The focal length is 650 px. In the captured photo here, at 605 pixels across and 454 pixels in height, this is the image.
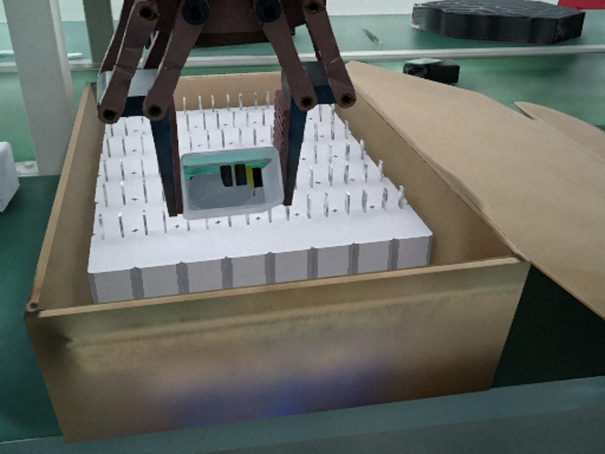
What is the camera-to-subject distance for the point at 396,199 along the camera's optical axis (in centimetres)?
48.5

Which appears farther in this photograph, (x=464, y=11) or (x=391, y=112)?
(x=464, y=11)

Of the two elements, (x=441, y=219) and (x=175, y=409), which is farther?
(x=441, y=219)

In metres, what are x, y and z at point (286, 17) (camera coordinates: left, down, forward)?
(0.006, -0.085, 0.262)

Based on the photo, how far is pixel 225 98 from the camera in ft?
2.19

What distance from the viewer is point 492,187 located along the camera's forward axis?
0.45m

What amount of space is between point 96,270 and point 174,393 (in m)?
0.10

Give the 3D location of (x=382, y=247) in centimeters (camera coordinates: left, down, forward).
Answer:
(-5.4, 1.4, 43.3)

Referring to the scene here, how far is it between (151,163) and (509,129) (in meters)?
0.36

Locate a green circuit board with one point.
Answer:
[220, 185]

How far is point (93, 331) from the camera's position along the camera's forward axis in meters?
0.31

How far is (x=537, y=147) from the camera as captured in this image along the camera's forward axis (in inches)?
24.44

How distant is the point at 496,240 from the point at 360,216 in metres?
0.12

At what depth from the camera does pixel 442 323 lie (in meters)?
0.35

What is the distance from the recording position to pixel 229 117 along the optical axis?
2.103ft

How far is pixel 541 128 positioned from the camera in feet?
2.35

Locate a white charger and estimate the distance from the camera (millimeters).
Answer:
(404, 246), 437 millimeters

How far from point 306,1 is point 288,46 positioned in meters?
0.02

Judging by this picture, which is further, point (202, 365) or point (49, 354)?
point (202, 365)
